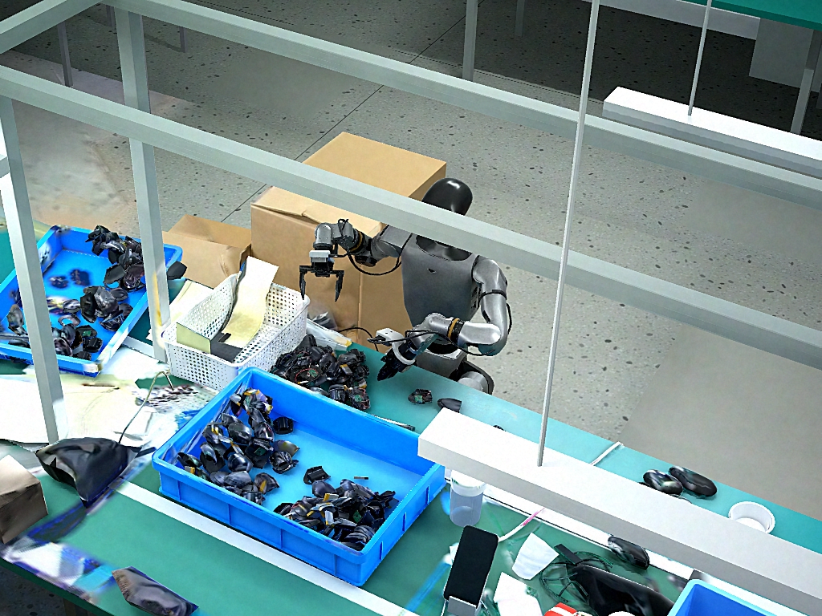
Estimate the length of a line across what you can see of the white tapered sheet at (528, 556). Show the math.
Actual size ≈ 7.4 cm
Edge pixels: (520, 548), (543, 569)
Size in pixels = √((543 - 520)² + (569 - 548)²) = 31 px
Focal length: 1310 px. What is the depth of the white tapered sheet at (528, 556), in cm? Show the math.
Depth = focal length · actual size / size in pixels = 1310 · 7.4 / 31 = 312.7 cm
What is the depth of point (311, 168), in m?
2.302
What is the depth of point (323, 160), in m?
4.360
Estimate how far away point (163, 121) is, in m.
2.420
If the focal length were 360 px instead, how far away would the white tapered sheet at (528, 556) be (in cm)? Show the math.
Depth = focal length · actual size / size in pixels = 360 · 7.4 / 31 = 85.9 cm
